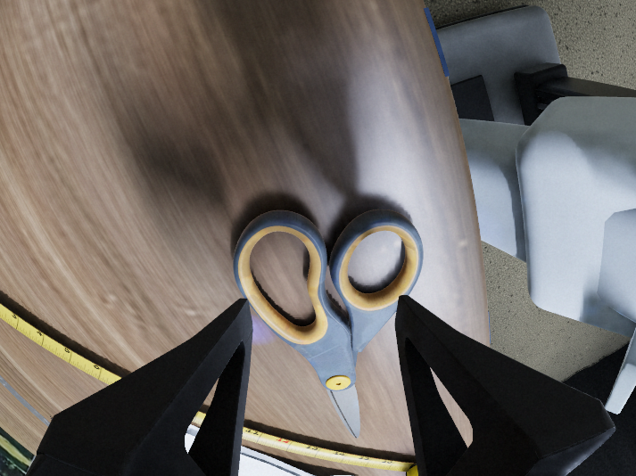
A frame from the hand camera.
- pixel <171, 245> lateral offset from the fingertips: left 3 inches
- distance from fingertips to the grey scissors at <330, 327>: 2 inches
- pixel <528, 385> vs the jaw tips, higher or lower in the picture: lower
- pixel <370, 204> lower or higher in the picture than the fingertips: higher
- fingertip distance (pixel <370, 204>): 2 inches
